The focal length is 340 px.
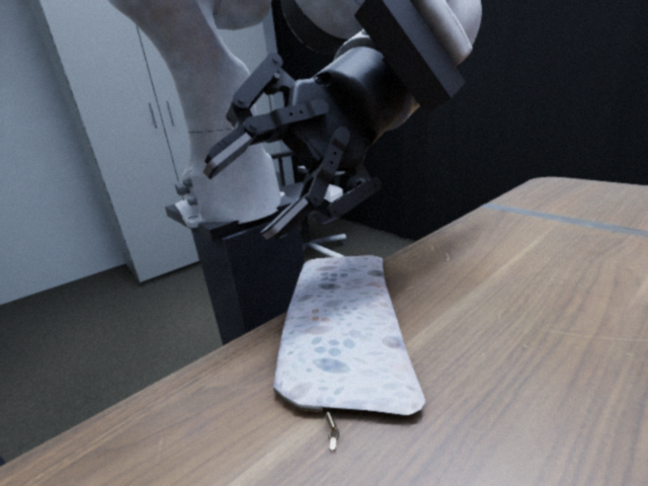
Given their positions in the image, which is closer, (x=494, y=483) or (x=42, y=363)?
(x=494, y=483)

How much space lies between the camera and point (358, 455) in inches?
7.62

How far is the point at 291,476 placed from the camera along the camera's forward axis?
0.186 meters

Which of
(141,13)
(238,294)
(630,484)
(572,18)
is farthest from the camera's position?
(572,18)

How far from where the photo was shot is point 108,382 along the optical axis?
1.485 meters

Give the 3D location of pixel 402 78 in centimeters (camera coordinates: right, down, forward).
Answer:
(6.0, -12.5, 26.2)

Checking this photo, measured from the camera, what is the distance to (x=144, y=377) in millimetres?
1493

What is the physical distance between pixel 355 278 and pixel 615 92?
5.445 ft

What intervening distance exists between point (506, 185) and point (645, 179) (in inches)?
21.57

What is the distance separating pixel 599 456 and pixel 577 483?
0.077ft

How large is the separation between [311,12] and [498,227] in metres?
0.346

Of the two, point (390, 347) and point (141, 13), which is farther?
point (141, 13)

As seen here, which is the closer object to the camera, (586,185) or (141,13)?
(141,13)

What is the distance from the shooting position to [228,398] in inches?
9.43

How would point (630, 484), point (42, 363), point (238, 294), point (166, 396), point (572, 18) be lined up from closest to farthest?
1. point (630, 484)
2. point (166, 396)
3. point (238, 294)
4. point (572, 18)
5. point (42, 363)

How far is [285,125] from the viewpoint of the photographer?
0.254 m

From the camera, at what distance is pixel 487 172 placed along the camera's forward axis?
1.907m

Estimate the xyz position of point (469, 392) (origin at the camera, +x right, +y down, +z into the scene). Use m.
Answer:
(0.095, 0.098, 0.225)

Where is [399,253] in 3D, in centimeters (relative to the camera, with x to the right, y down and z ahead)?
(9.2, 1.3, 41.8)

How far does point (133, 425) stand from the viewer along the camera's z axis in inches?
8.91

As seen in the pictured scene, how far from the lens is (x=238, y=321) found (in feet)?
1.973

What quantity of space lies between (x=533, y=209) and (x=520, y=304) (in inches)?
10.48

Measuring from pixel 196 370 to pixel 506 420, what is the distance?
0.712 feet
